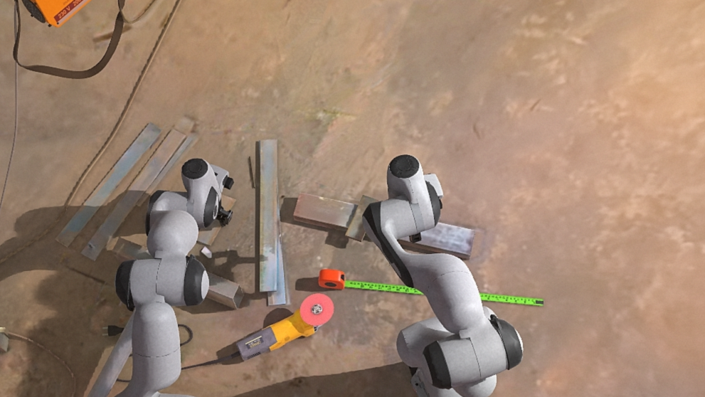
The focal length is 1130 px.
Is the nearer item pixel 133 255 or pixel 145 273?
pixel 145 273

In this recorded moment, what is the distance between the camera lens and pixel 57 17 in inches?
115.30

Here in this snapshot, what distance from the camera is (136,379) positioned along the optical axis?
2.615 m

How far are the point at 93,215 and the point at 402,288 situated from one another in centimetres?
93.3

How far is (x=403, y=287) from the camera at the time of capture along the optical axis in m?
3.177

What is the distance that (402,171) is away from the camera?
8.543 ft

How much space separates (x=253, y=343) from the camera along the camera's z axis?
10.091 ft

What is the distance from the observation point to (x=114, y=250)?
10.385 feet

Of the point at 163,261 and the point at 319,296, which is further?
the point at 319,296

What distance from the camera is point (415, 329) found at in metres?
2.712

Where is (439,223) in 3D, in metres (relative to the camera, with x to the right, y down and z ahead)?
(0.248, 0.070, 3.216)

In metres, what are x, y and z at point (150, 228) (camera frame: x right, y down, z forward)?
(-0.503, 0.073, 2.805)

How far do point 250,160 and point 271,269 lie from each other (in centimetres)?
35.9

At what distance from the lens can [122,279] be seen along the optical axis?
8.571ft

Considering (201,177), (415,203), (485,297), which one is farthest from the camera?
(485,297)

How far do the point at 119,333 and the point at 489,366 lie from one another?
1216 mm

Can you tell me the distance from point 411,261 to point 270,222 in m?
0.868
